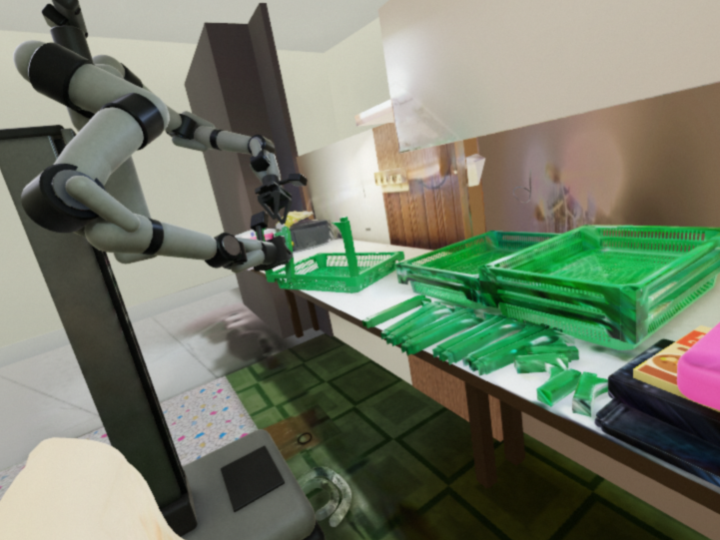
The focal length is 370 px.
Can you tell me whether the surface at [185, 241] or the green bar seen at [486, 350] is closer to the camera? Format: JSON

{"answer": "green bar seen at [486, 350]"}

Can you tell me whether the surface at [514, 242] or the surface at [432, 320] is closer to the camera? Format: JSON

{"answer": "surface at [432, 320]"}

Can you tell me whether the surface at [494, 234] or the surface at [255, 219] is closer to the camera? Format: JSON

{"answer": "surface at [255, 219]"}

What depth does the camera see the surface at [525, 348] at in cm? Format: JSON

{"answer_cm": 55.8}

please estimate depth for the surface at [126, 249]
I need it in cm. Format: JSON

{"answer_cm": 59.6}

